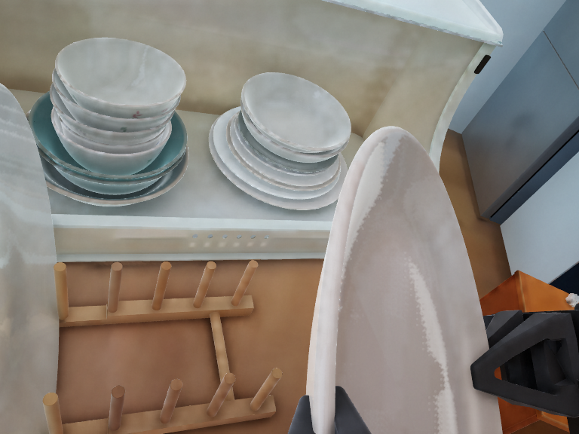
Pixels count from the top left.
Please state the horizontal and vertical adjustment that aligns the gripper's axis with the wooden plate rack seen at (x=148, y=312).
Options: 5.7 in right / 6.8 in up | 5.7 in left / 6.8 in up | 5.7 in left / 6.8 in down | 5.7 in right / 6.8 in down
5.7 in left / 6.8 in down
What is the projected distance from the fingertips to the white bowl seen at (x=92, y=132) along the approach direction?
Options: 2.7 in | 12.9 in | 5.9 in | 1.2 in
12.9 in
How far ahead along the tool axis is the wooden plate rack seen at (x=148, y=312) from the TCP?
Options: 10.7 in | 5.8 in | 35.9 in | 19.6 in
10.7 in
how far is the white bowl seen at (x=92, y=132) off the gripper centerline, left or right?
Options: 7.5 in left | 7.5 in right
7.5 in left
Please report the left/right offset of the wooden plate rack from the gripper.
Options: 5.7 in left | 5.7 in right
5.7 in left
